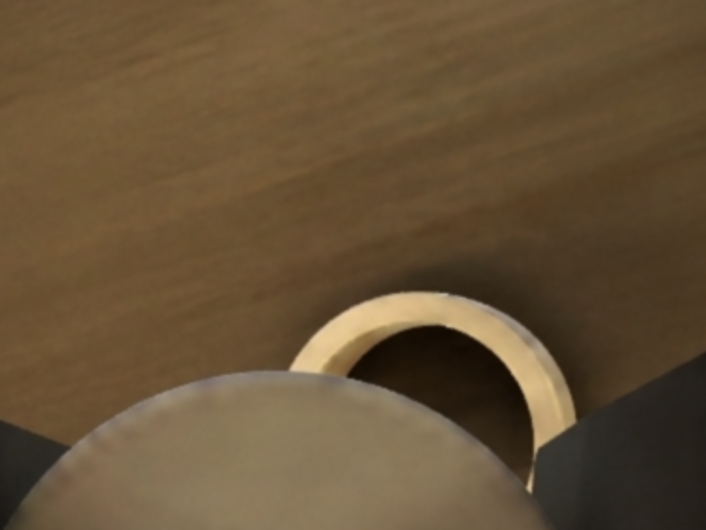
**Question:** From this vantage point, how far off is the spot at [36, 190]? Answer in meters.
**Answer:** 0.203

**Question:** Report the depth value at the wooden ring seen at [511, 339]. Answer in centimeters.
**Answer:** 16.4

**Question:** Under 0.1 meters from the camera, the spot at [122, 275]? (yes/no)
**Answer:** no

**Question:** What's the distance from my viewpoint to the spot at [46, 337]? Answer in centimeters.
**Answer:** 20.1

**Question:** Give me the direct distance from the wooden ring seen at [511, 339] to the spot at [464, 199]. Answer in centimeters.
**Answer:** 2.7

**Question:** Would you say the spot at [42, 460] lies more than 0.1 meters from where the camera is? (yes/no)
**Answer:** no

